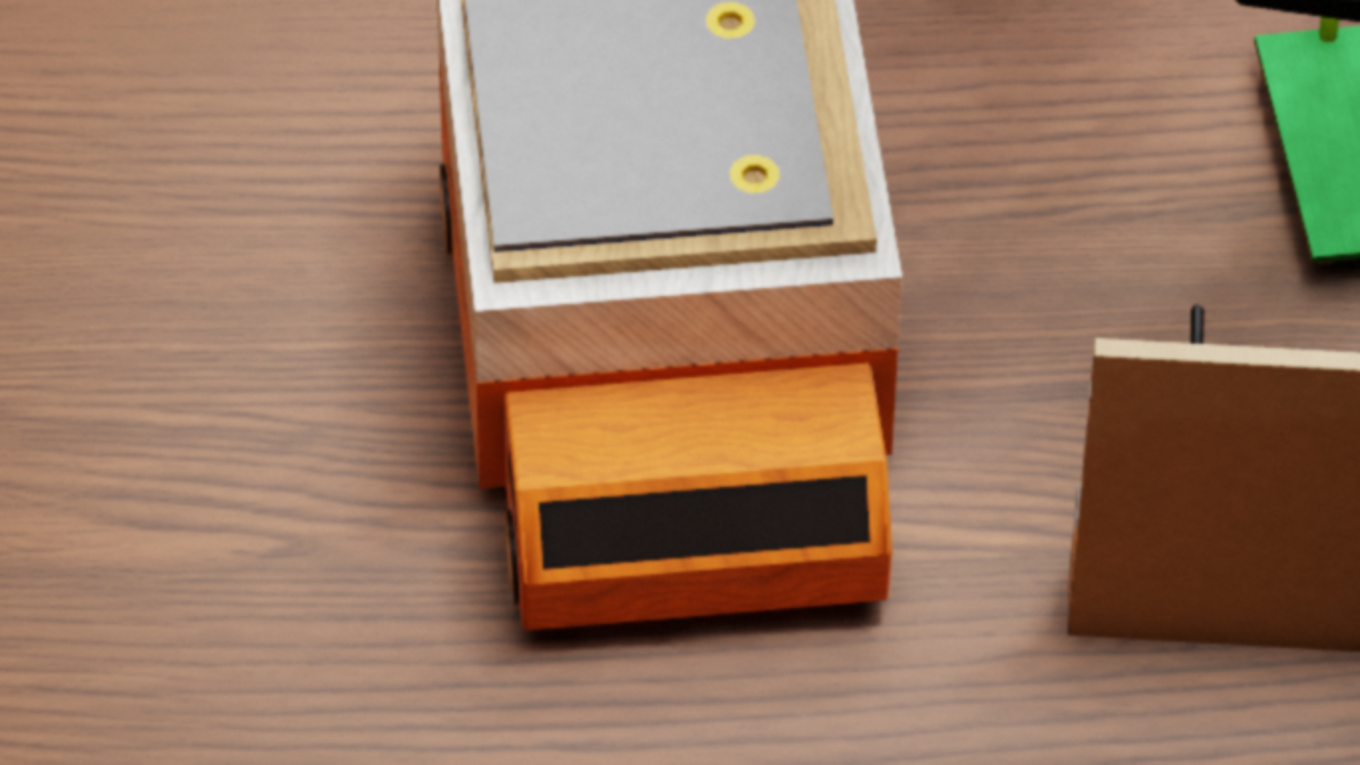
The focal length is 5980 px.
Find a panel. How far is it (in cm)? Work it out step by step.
Location: (587, 68)
Edges: (479, 122), (812, 96)
Size in the image = √((812 - 479)² + (122 - 96)²) = 334 px
True size ≈ 12.4 cm
Depth = focal length · true size / size in the image = 5980 · 12.4 / 334 = 222.0 cm
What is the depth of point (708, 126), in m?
2.21
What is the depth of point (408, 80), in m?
2.40
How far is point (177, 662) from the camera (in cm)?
220.7
